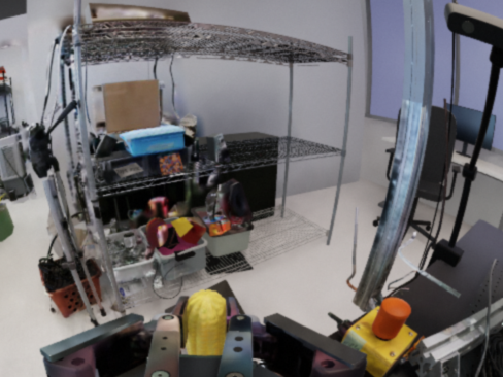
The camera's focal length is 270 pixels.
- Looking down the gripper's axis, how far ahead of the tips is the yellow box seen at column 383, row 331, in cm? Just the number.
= 5.7
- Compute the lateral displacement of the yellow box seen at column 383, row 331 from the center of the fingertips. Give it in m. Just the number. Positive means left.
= -0.196
